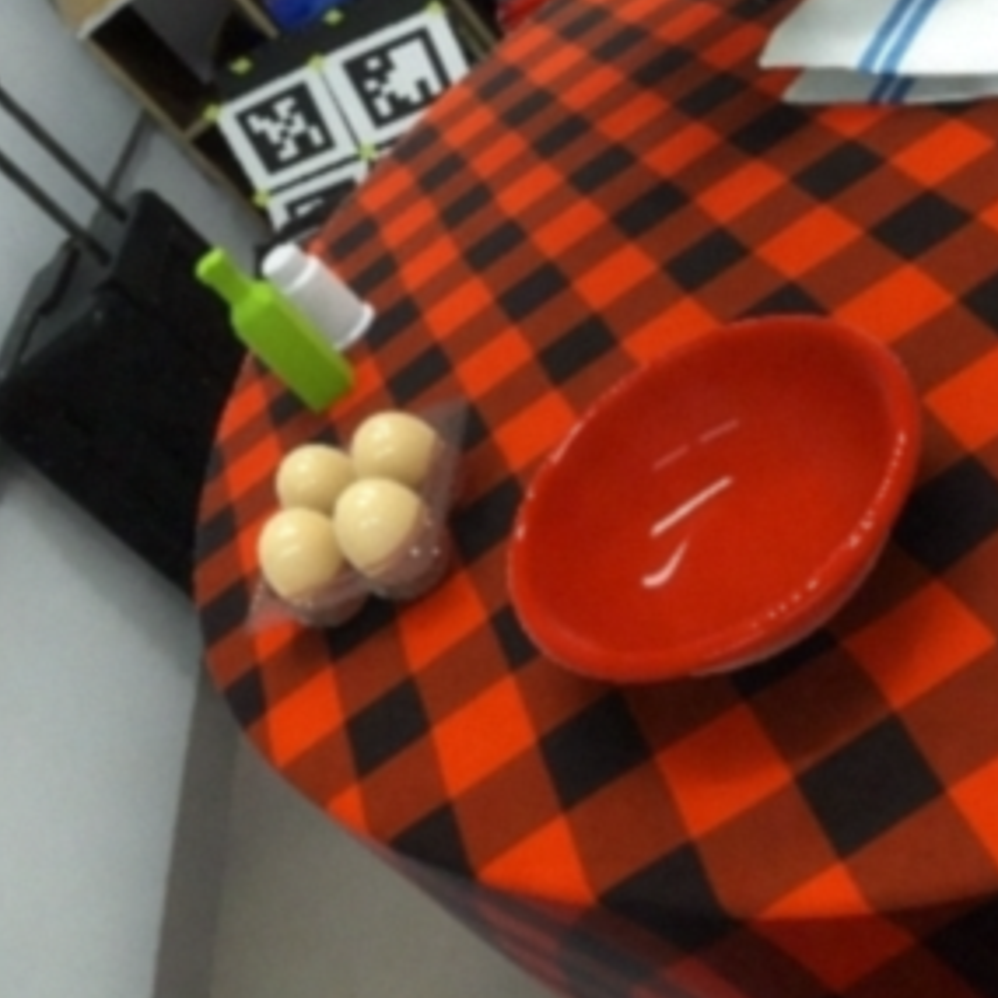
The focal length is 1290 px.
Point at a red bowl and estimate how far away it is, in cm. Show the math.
Pixel: (628, 551)
Edges: (560, 661), (878, 343)
Size in the image = √((878 - 560)² + (661 - 343)²) = 450 px
Actual size ≈ 15.8 cm
Distance from the camera = focal length · actual size / size in the image = 1290 · 15.8 / 450 = 45.3 cm
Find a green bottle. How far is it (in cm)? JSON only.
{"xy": [316, 369], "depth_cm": 74.4}
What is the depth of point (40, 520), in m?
1.801
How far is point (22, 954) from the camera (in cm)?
145.5
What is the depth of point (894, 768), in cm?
39.1
